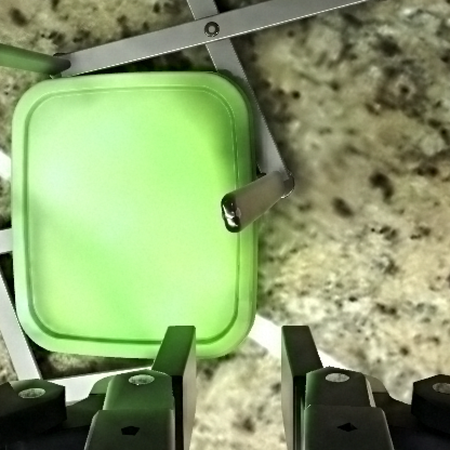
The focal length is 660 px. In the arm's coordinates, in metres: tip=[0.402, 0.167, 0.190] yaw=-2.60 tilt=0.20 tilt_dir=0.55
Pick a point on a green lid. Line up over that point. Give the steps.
Green lid: pixel (84, 173)
Where the gripper would land: (286, 278)
Error right in the image ≈ -0.080 m
Error up in the image ≈ 0.041 m
Image right, in the arm's axes = (cos(yaw), sin(yaw)) = (cos(-2.60), sin(-2.60)) = (-0.857, -0.516)
Image up, in the arm's axes = (-sin(yaw), cos(yaw)) = (0.516, -0.857)
Move = error right × image right + error up × image up = -0.080 × (-0.857, -0.516) + 0.041 × (0.516, -0.857) = (0.090, 0.006) m
Target = tip + move = (0.402, 0.167) + (0.090, 0.006) = (0.492, 0.173) m
Distance to move = √(0.090² + 0.006²) = 0.090 m
Already lined up (within 0.02 m)? 0.090 ≥ 0.02, so no
